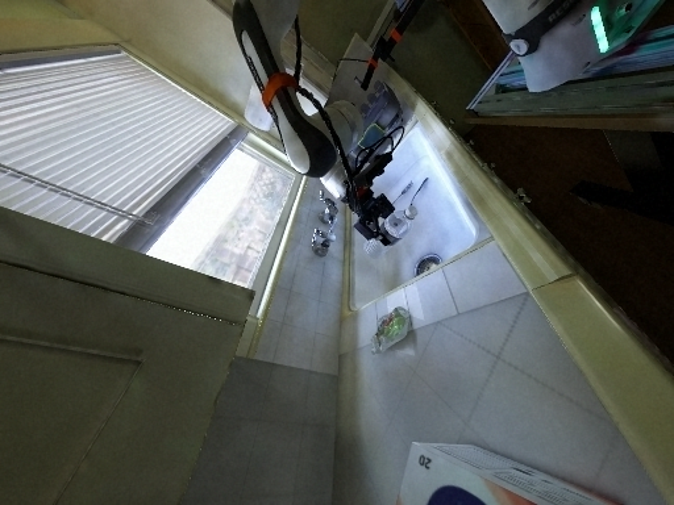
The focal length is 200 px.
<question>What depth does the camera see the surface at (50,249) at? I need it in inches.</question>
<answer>7.1</answer>
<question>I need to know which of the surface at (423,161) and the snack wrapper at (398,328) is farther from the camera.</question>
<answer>surface at (423,161)</answer>
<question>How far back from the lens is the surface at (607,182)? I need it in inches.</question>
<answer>37.2</answer>
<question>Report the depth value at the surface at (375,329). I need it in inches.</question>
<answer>21.3</answer>
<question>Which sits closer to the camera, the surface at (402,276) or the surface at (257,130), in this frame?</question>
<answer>surface at (402,276)</answer>
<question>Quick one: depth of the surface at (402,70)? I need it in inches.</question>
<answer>62.3</answer>
